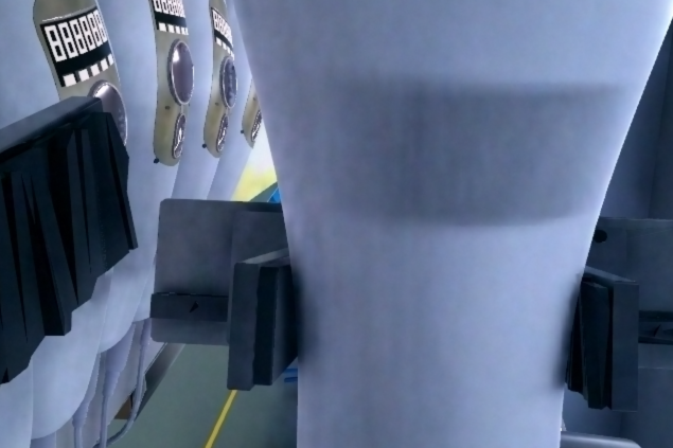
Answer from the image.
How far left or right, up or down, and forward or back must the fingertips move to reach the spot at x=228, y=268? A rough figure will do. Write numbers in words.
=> six centimetres left, seven centimetres down, ten centimetres forward
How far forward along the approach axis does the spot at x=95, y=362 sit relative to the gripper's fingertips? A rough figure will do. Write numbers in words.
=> seventeen centimetres
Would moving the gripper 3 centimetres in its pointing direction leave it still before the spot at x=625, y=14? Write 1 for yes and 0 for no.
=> 0
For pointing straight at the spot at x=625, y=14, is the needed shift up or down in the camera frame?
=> up
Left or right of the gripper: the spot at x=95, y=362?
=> left
